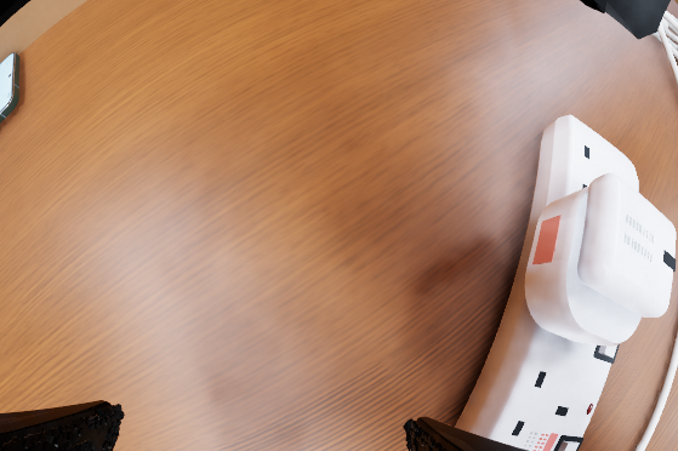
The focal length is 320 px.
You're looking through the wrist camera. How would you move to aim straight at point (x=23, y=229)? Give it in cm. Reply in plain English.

Slide 15.3 cm to the left and 4.9 cm up.

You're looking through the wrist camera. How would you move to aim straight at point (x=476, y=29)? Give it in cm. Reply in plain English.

Slide 12.5 cm to the right and 17.5 cm up.

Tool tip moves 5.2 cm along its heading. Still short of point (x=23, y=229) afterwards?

yep

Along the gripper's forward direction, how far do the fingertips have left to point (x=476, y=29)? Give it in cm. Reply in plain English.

9.5 cm along the approach axis.

